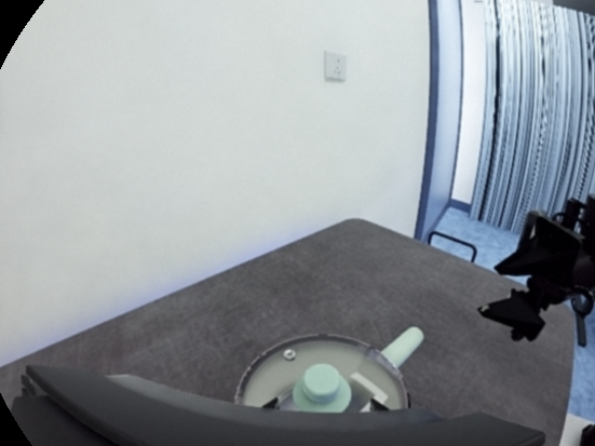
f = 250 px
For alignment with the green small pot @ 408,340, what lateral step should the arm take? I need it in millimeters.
Right by 101 millimeters
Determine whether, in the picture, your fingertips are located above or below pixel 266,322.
Below
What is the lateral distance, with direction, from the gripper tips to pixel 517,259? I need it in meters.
Right by 0.167 meters
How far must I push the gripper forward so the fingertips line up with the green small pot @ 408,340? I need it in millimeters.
Approximately 136 millimeters
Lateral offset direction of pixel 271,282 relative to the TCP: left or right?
Left
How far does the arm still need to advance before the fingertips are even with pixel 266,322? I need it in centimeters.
Approximately 31.9 centimeters
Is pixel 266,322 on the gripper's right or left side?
Left
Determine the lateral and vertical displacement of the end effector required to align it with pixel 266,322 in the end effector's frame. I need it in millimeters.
Left by 116 millimeters and down by 36 millimeters
